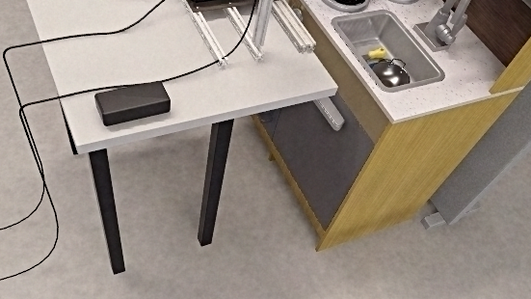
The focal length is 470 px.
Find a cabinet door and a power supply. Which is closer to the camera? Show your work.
Cabinet door: pixel (325, 141), depth ≈ 127.0 cm
Power supply: pixel (142, 105), depth ≈ 86.7 cm
Depths: 86.7 < 127.0
Closer: power supply
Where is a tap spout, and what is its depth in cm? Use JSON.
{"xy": [457, 16], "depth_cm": 98.6}
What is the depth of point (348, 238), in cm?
152.2
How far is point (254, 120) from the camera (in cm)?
165.3
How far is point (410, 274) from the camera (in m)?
1.511
